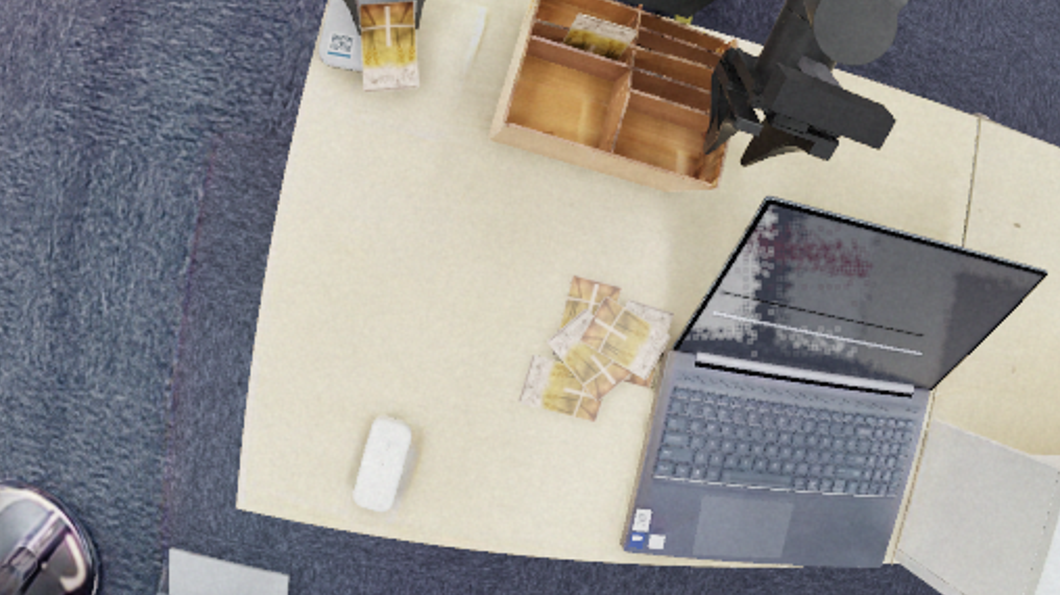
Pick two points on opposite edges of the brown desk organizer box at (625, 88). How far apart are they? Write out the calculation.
Real size: about 16.1 cm
Edge pixels: (600, 173), (648, 12)
Size in the image = sqrt((648 - 600)^2 + (173 - 12)^2) = 168 px
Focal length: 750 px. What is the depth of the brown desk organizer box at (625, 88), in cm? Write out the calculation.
Depth = focal length * real size / size in the image = 750 * 16.1 / 168 = 71.9 cm
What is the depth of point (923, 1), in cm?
177.4
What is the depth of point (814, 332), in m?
0.762
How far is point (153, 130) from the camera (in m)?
1.303
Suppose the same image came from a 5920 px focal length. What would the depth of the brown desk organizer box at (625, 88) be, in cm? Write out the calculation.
Depth = focal length * real size / size in the image = 5920 * 16.1 / 168 = 567.3 cm
